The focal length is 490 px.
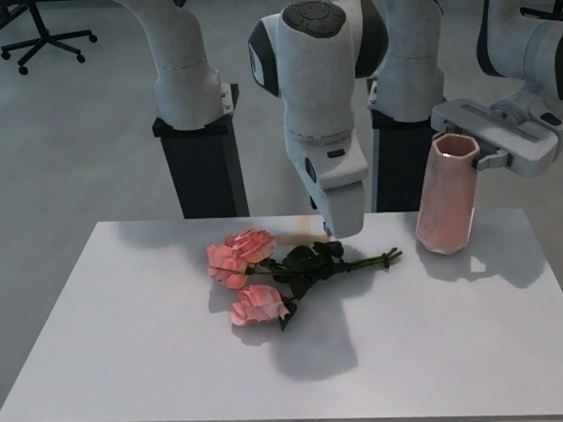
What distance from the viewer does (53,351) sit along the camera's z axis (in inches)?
29.29

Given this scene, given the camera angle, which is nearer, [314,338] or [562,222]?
[314,338]

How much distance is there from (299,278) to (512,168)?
1.175 feet

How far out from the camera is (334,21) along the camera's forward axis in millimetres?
511

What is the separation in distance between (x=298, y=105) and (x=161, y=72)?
606mm

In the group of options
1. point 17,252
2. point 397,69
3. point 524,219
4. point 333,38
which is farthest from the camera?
point 17,252

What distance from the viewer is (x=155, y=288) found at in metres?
0.817

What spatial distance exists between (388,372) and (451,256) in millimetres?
249

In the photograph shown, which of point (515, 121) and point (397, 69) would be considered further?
point (397, 69)

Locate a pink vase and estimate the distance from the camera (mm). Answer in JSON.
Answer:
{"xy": [454, 196], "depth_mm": 717}

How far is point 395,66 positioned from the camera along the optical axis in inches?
40.13

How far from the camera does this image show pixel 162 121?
3.791ft

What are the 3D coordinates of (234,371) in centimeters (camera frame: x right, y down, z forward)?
(-6.3, 22.2, 68.4)

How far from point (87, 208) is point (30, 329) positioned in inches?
25.42

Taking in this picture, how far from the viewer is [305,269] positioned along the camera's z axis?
2.504 feet

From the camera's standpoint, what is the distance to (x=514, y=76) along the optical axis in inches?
30.64

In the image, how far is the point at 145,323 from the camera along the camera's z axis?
0.765 m

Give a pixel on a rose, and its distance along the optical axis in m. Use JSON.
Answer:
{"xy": [246, 254], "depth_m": 0.727}

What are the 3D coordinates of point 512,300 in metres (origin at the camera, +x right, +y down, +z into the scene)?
(0.354, 0.138, 0.720)
